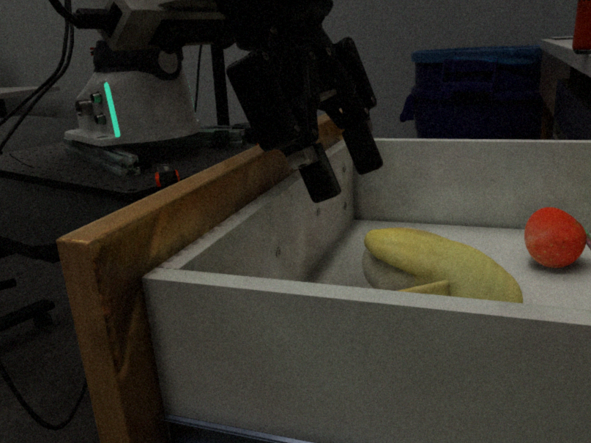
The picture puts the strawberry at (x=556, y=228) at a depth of 0.44 m.
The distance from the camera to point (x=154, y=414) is 0.28 m.
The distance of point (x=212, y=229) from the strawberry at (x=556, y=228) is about 0.29 m.
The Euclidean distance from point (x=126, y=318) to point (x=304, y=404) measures 0.09 m.
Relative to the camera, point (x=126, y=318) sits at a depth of 0.26 m.
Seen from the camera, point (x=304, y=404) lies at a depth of 0.26 m.
